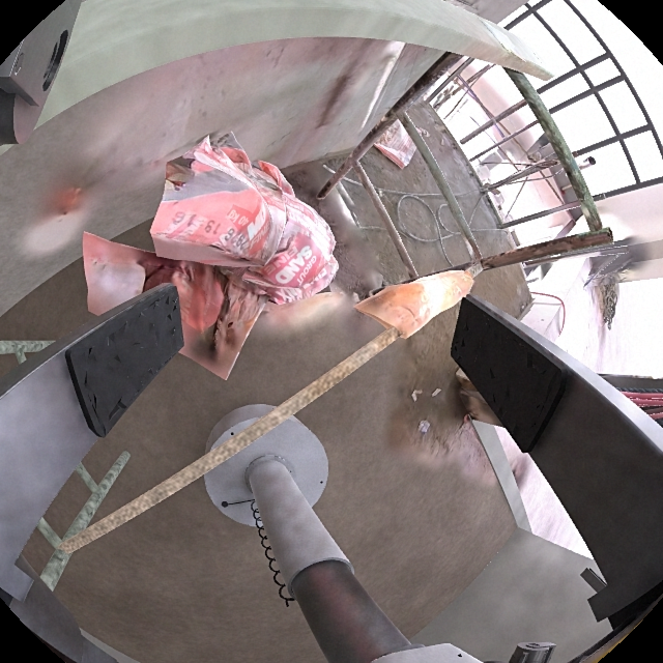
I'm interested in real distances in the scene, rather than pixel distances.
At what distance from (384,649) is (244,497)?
2.886 ft

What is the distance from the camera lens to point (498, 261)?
77.2cm

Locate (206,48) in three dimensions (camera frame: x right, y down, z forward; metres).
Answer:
(-0.099, -0.225, 0.138)

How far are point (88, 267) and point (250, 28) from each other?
0.780 m

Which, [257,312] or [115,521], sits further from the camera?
[257,312]

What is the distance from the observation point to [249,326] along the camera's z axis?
1075mm

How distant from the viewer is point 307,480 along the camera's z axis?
1.099m

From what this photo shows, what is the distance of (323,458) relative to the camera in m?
1.129

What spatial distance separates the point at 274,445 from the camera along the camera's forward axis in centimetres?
105.4

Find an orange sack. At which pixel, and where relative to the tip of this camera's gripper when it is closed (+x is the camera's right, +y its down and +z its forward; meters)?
(423, 298), offset (0.233, -0.078, 0.610)

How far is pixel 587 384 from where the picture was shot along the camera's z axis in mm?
39

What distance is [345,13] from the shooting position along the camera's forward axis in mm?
155

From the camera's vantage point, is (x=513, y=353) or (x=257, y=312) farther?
(x=257, y=312)

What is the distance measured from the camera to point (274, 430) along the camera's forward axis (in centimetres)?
105.7

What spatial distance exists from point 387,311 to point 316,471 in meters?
0.783

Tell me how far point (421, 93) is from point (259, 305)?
94.6 centimetres

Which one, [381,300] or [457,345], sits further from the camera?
[381,300]

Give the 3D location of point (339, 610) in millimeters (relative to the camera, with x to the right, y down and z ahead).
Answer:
(14, 487, 345)
